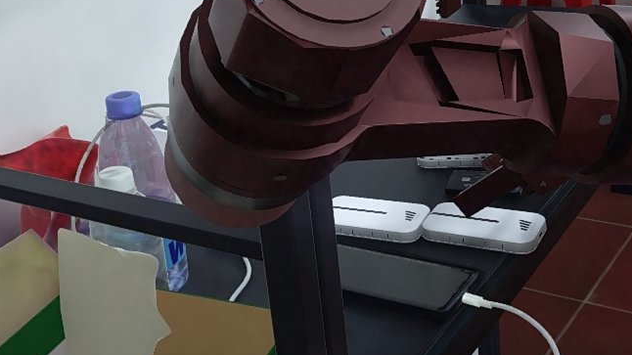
z offset the white pocket router at (518, 233) from the point at (293, 222) ... 0.345 m.
the black rectangular slab at (388, 280) minus the point at (223, 9) depth ... 0.573 m.
foreground pick, the point at (457, 283) vs the beige irregular sheet at (115, 298) ... The beige irregular sheet at (115, 298).
more distant of the point at (290, 147) / the point at (476, 302) ... The point at (476, 302).
the point at (412, 59) vs the point at (248, 118) closest ... The point at (248, 118).
